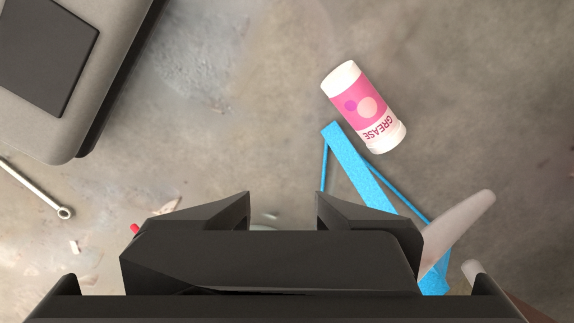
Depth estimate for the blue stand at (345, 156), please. 33 in.
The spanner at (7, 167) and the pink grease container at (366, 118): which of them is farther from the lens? The spanner.
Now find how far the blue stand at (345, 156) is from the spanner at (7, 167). 35 in.
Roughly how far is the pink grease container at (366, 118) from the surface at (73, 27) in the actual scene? 23 in.
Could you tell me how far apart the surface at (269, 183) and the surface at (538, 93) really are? 28 in.
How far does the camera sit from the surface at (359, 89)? 30 in.
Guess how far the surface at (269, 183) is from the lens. 38 in.
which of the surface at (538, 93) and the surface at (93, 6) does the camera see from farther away The surface at (538, 93).
